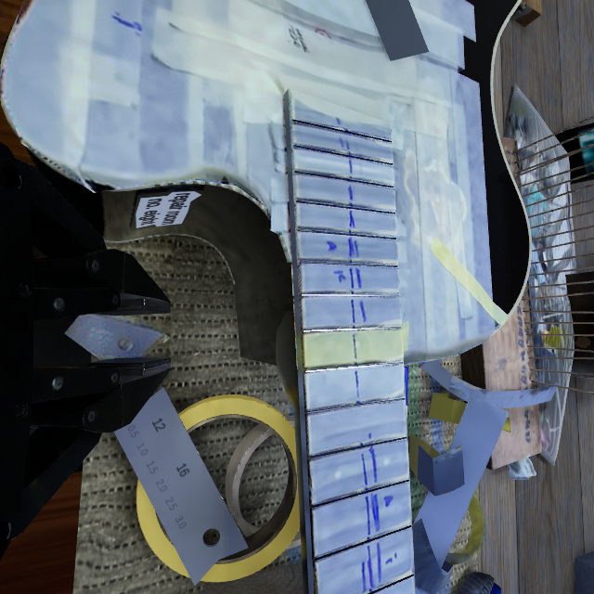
**how far is the hand from the grey-brown tape roll at (253, 438) at the finger tips
Options: 3.0 cm | 10.2 cm | 1.6 cm | 5.5 cm**
10.2 cm

**How far laterally do the gripper fingers have to travel to be aligned with the yellow masking tape roll at (282, 532)?
Options: left 5.8 cm | right 5.8 cm**
right 5.8 cm

**How far is the fingertip position from the blue-grey gauge plate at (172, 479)?
Options: 8.5 cm | 13.9 cm | 22.8 cm**
8.5 cm

**Sideways distance, fingertips to the wooden fret wire holder board at (503, 362)?
Options: right 23.4 cm | left 23.4 cm**
right 23.4 cm

**After going 30 cm forward, am I still short of the wooden fret wire holder board at (503, 362)?
Options: No | Yes**
No

**What's the distance to the yellow masking tape roll at (282, 532) from the camera position?
Options: 20.4 cm | 10.8 cm**
20.4 cm

**In the wrist camera's image, what's the vertical gap between the yellow masking tape roll at (282, 532) and the gripper's pointing direction?
Options: up 11.2 cm | down 11.2 cm**
down 11.2 cm

